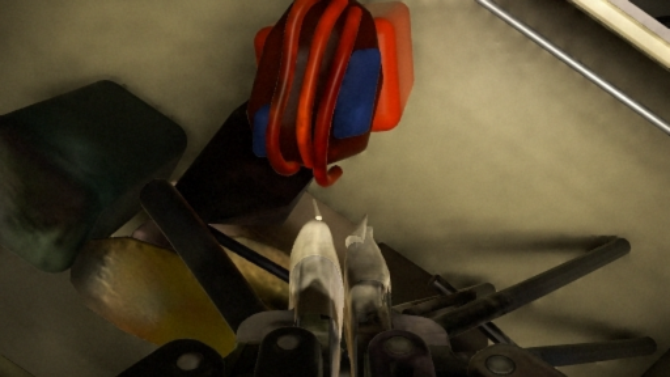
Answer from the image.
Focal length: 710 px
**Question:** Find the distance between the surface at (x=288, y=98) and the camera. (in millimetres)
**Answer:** 311 millimetres

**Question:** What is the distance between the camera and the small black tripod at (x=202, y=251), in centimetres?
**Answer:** 29.7 centimetres

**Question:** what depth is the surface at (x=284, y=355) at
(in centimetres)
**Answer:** 13.0 centimetres

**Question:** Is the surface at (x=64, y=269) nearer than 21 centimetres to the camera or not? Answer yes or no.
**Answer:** no

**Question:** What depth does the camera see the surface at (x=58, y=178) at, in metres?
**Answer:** 0.357 metres

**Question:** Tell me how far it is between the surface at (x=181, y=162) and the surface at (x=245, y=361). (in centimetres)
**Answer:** 37.1 centimetres

